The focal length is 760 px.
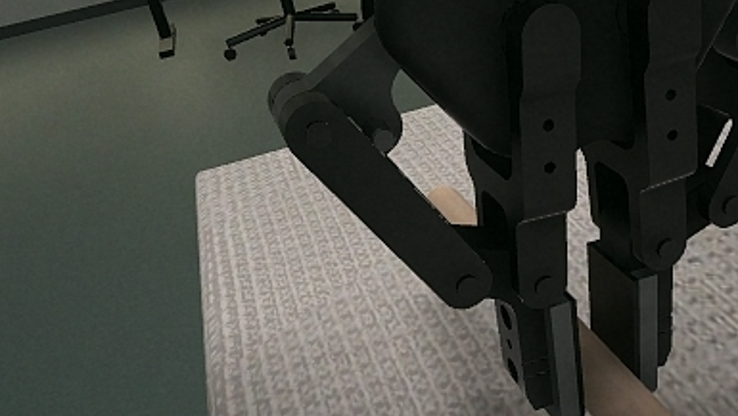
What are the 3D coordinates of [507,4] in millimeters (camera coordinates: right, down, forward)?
(26, -38, 142)

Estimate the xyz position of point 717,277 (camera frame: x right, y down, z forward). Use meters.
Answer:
(0.135, 0.027, 0.285)

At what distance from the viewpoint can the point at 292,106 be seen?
0.463 ft

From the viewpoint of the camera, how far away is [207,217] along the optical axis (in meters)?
0.437

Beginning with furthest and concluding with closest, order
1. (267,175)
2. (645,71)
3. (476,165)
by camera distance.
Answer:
1. (267,175)
2. (476,165)
3. (645,71)

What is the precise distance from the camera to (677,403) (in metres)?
0.235

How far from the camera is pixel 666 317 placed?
18.8 cm

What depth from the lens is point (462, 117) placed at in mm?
152

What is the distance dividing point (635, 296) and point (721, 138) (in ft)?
0.803

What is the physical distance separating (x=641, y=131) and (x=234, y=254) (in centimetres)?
26.9

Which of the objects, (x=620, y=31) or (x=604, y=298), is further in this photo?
(x=604, y=298)

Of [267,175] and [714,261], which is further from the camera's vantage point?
[267,175]

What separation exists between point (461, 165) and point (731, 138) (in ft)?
0.841

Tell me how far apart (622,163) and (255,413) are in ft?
0.558

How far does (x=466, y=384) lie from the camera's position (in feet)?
0.876

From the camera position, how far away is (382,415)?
0.264 metres

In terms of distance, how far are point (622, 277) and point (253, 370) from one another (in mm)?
168

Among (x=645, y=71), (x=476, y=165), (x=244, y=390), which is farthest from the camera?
(x=244, y=390)

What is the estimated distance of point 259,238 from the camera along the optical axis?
15.75 inches

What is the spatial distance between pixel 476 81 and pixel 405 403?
151 millimetres

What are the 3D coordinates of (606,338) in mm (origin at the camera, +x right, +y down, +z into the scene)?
(63, 34, 197)

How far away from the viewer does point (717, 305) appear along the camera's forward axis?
0.888ft
